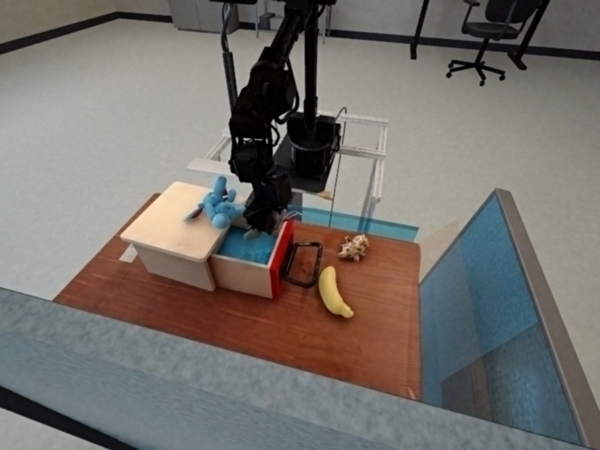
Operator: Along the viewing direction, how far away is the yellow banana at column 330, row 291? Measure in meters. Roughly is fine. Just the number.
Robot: 0.48
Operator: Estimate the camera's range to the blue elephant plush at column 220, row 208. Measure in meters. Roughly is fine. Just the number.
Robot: 0.47
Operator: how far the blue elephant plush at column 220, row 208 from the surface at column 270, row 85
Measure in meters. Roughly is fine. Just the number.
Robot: 0.21
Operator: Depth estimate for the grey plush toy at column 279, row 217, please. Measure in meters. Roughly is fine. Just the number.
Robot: 0.44
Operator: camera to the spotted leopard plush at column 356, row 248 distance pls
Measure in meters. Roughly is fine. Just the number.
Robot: 0.56
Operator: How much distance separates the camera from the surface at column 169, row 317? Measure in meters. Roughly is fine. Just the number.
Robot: 0.48
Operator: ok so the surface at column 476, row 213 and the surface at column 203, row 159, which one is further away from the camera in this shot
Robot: surface at column 203, row 159
